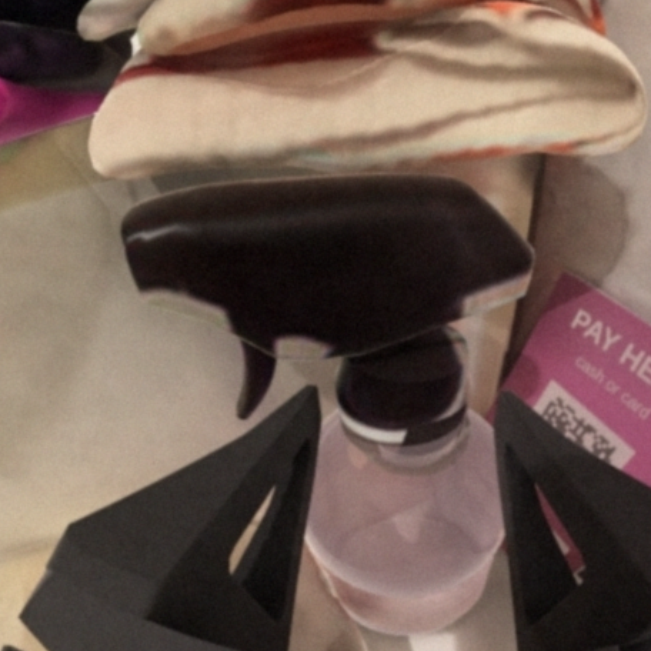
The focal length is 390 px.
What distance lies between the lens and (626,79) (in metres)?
0.062

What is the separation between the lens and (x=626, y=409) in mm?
126

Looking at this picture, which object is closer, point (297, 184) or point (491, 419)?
point (297, 184)

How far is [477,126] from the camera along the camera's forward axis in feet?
0.252

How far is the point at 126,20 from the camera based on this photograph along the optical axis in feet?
0.213

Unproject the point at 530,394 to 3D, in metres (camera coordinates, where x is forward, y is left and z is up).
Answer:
(0.177, -0.101, -0.038)

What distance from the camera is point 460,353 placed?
0.093 meters

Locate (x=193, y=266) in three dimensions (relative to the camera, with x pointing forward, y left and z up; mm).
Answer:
(70, 25, 10)

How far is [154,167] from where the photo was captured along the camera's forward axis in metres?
0.074

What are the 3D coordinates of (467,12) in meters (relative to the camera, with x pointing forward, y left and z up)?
(0.066, -0.030, 0.073)

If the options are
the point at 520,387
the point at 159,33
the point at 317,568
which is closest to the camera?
the point at 159,33

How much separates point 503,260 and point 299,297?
0.044 m

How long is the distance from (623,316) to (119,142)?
0.587ft

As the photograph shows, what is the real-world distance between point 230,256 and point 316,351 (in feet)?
0.091

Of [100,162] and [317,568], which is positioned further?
[317,568]

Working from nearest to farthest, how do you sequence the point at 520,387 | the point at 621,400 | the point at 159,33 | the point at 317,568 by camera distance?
the point at 159,33 < the point at 621,400 < the point at 317,568 < the point at 520,387

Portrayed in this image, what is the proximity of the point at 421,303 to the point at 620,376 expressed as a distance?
0.114 m

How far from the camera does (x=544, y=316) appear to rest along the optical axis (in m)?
0.167

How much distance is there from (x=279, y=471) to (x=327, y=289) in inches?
1.52

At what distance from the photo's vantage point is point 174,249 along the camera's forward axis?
6.8 centimetres

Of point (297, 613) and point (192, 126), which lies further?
point (297, 613)

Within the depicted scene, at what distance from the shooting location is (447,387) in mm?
90

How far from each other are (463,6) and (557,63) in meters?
0.028
